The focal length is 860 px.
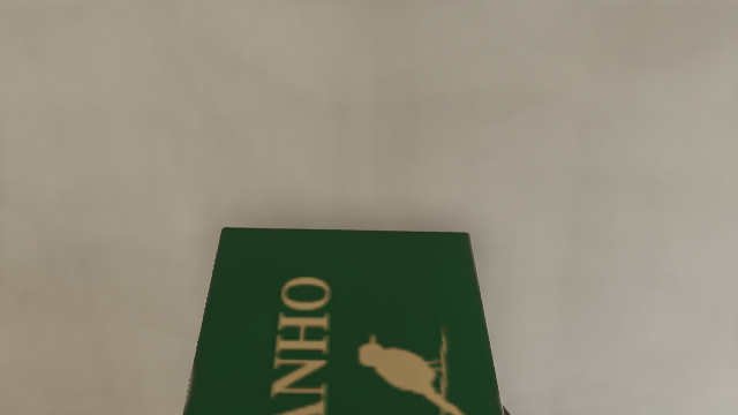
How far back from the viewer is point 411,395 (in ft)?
0.28

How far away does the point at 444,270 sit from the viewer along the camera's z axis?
0.10 m

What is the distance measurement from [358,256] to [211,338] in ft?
0.07

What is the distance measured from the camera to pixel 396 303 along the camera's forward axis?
0.10 m

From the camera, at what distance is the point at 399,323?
0.09 meters

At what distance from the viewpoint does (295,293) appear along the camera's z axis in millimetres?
98

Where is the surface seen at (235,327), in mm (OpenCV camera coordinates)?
(-15, 13, 93)

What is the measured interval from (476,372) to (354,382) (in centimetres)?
1.3

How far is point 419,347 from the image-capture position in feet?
0.30

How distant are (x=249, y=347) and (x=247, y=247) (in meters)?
0.02

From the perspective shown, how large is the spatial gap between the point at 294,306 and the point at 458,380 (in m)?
0.02

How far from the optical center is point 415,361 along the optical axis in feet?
0.29

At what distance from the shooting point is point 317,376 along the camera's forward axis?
8.7 centimetres

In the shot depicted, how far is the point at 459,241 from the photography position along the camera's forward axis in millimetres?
107

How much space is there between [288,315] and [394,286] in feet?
0.04

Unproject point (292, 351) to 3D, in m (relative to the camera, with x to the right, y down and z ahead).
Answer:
(-0.008, 0.015, 0.090)

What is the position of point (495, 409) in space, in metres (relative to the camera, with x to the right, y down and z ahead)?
(0.012, 0.020, 0.084)

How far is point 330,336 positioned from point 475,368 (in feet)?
0.05
